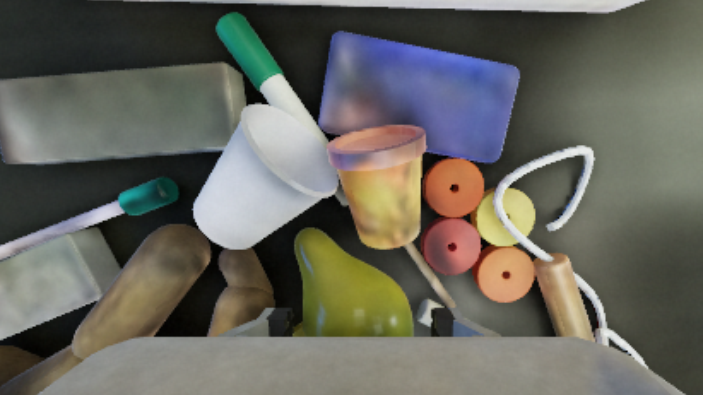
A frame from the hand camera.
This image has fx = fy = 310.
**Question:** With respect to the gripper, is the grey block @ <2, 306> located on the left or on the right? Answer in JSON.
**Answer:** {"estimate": "left"}

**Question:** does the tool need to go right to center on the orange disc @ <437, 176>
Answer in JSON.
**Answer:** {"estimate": true}

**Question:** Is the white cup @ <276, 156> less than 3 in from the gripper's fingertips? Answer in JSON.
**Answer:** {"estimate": false}

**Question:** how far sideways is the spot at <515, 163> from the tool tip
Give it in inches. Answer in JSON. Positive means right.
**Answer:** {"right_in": 4}

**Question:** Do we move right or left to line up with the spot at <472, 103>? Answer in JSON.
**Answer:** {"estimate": "right"}

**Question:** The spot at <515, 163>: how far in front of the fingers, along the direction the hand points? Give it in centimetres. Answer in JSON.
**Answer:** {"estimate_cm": 3}

